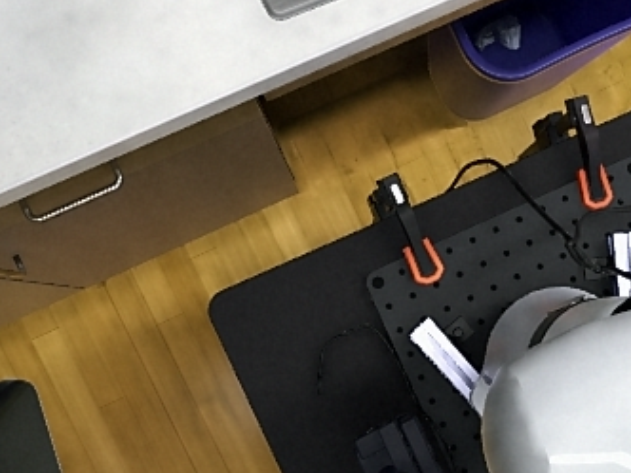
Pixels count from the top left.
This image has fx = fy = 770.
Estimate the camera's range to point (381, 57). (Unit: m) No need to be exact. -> 1.6 m or so.
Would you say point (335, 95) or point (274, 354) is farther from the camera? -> Point (335, 95) lies farther out.
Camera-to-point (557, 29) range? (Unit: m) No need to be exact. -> Looks like 1.6 m.
